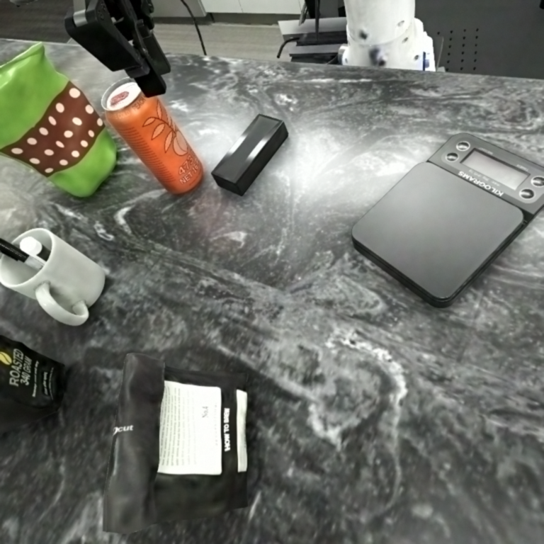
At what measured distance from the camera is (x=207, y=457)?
337mm

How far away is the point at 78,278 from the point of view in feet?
1.640

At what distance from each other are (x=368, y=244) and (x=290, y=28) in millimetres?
846

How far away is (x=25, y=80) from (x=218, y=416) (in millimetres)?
488

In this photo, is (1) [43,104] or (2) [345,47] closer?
(1) [43,104]

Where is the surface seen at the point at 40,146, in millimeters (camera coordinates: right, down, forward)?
(-328, -178, 555)

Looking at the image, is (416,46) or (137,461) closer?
(137,461)

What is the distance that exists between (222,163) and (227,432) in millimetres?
348

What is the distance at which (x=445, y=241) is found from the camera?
0.396 metres

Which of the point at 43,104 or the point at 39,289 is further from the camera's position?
the point at 43,104

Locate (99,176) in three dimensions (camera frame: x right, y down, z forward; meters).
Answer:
(-0.276, -0.153, 0.627)

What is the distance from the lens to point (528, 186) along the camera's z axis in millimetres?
411

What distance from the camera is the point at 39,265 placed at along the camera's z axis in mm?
496

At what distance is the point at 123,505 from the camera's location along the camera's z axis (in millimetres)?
260

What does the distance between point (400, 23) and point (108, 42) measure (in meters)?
0.502

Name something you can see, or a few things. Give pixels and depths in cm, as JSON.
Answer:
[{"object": "green snack bag", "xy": [66, 149], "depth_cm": 58.0}, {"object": "orange can", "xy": [144, 135], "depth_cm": 47.2}, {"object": "black kitchen scale", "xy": [437, 231], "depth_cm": 40.4}, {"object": "black rectangular block", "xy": [263, 137], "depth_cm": 53.7}, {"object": "black packet", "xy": [190, 415], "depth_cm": 34.7}]

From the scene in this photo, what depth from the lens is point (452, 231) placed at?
39.9cm

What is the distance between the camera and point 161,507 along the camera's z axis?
29.5cm
